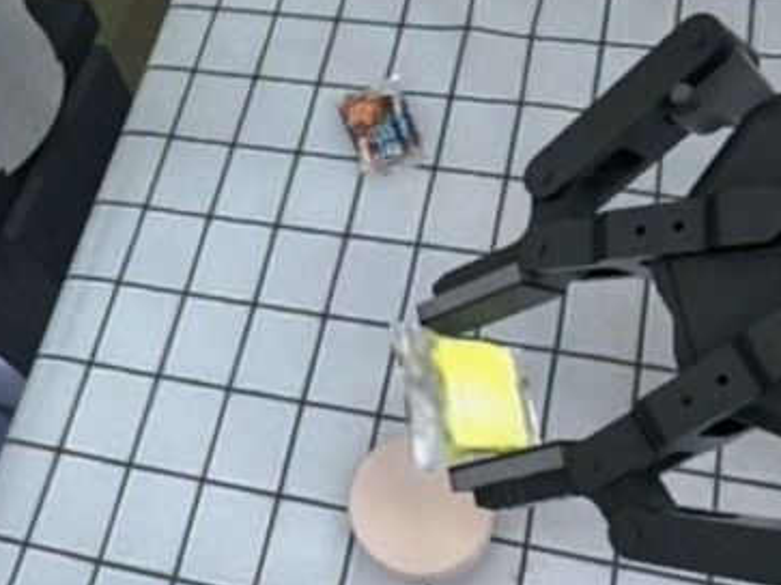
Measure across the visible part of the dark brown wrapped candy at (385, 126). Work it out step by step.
Physical span: about 3.5 cm
Edge pixels: (353, 140), (413, 116)
Span in the image = sqrt((413 - 353)^2 + (140 - 116)^2) = 65 px
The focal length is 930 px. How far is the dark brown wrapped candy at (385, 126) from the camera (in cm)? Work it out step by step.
Depth = focal length * physical span / span in the image = 930 * 3.5 / 65 = 50.1 cm
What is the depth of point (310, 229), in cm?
49.5
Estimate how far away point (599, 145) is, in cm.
23.1
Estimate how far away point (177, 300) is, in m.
0.49
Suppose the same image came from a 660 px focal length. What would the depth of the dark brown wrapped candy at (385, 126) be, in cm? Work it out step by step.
Depth = focal length * physical span / span in the image = 660 * 3.5 / 65 = 35.5 cm
